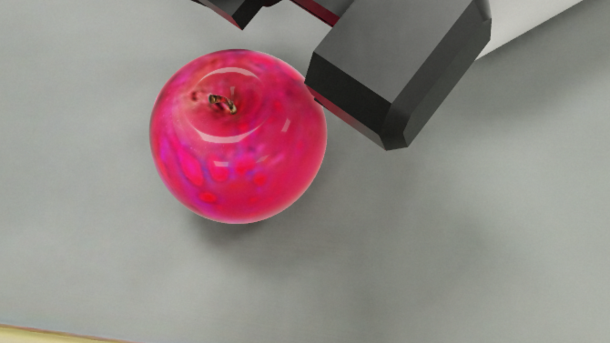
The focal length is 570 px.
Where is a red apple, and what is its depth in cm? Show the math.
Position in the image: (260, 150)
Edges: (191, 61), (283, 210)
Span in the image = √((283 - 191)² + (210 - 61)²) = 175 px
Physical span ≈ 7.9 cm
Depth = focal length × physical span / span in the image = 570 × 7.9 / 175 = 25.7 cm
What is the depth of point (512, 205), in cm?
30.2
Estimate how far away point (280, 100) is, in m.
0.246
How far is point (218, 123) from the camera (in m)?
0.241
